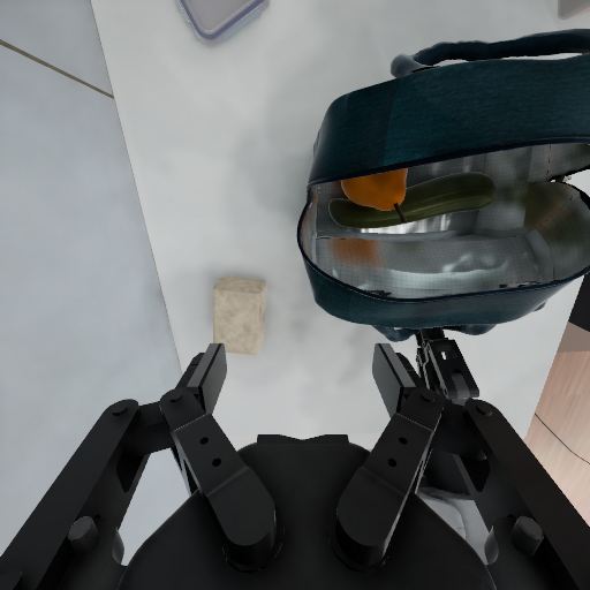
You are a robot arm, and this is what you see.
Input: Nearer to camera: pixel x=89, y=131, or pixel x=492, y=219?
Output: pixel x=89, y=131
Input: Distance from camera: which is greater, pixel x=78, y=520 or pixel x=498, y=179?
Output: pixel x=498, y=179
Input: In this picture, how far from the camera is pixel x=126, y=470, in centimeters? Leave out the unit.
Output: 9.8
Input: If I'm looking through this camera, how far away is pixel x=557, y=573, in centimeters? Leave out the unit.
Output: 6.0
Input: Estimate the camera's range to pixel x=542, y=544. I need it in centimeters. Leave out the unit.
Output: 6.4
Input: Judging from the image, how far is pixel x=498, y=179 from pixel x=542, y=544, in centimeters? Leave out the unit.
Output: 35.6
